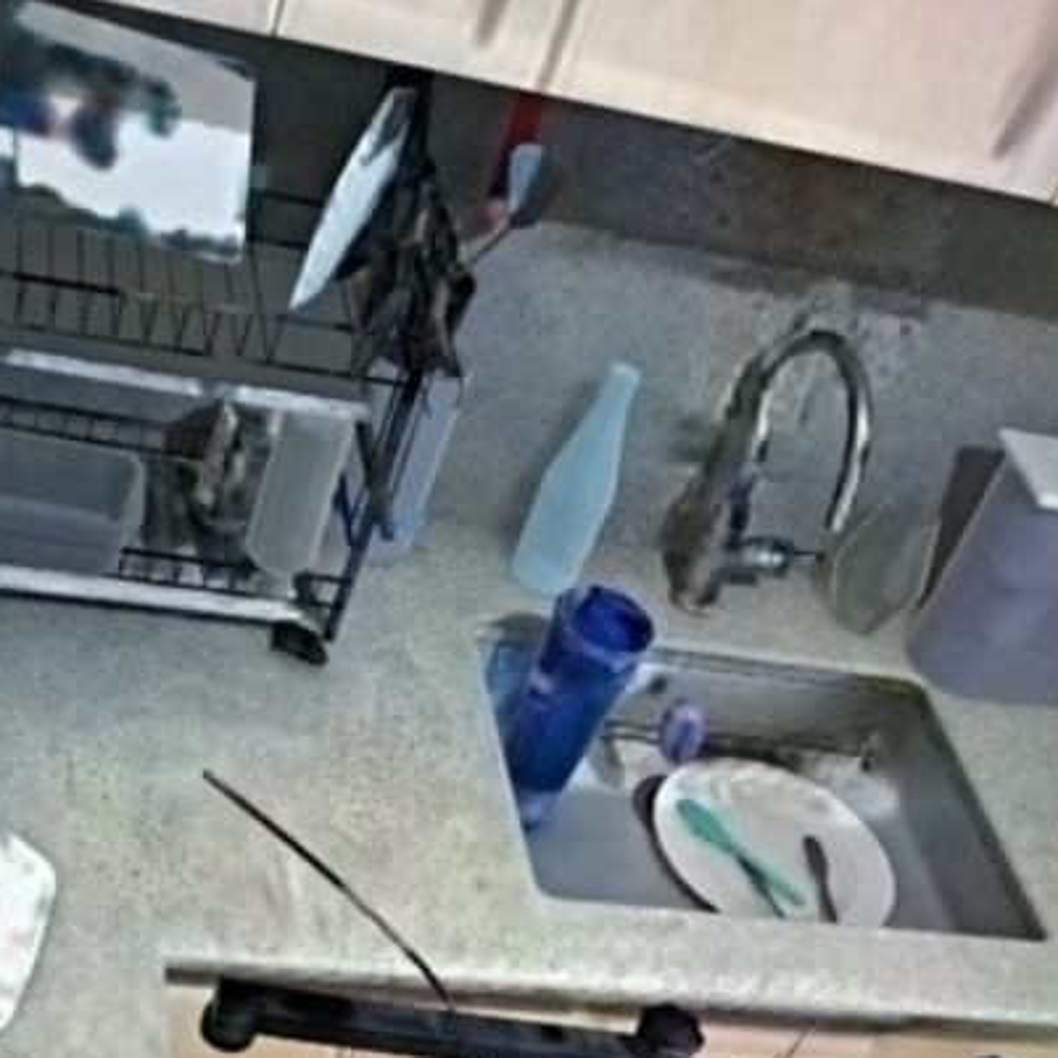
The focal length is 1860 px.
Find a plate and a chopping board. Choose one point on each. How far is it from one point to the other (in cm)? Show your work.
Plate: at (346, 225), depth ≈ 155.6 cm
Chopping board: at (122, 133), depth ≈ 154.7 cm
Gap across the image ≈ 20.1 cm
Depth gap = 155.6 - 154.7 = 0.9 cm
Total distance = √(gap across the image² + depth gap²) = √(20.1² + 0.9²) = 20.1 cm
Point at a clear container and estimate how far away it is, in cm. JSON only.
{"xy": [67, 505], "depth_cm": 173.3}
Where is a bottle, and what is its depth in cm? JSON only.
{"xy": [558, 558], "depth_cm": 188.4}
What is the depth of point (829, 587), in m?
2.08
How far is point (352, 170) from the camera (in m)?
1.51
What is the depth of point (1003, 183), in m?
1.45
